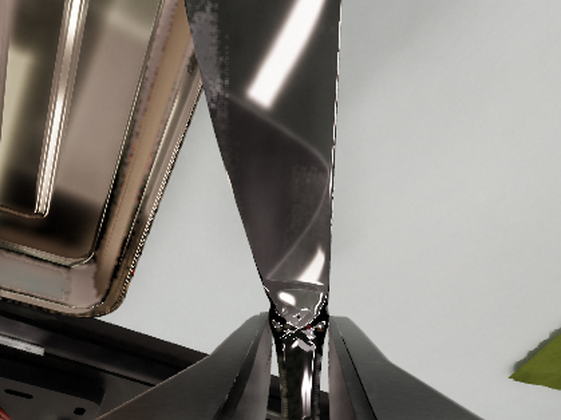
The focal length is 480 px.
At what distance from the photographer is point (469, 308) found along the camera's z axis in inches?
9.78

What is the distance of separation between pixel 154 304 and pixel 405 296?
129 mm

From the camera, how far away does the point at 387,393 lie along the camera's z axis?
61mm

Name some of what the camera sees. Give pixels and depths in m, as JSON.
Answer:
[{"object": "silver knife", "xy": [264, 67], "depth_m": 0.070}]

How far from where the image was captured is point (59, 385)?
28.8 cm

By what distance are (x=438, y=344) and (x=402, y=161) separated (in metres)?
0.133

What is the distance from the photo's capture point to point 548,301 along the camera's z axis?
0.242 metres

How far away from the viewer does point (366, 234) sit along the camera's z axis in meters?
0.216

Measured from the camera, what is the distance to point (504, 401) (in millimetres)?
312

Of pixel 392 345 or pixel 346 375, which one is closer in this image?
pixel 346 375

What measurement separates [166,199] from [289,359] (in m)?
0.112

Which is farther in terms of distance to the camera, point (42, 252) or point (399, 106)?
point (42, 252)

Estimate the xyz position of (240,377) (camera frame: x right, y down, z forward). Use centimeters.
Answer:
(-0.5, 2.4, 6.9)

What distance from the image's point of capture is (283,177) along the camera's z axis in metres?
0.083

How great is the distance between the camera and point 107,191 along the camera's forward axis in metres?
0.204

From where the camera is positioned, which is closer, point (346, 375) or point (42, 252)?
point (346, 375)

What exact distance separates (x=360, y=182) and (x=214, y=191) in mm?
61

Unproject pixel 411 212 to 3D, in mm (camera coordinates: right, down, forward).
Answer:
(57, 1, 206)
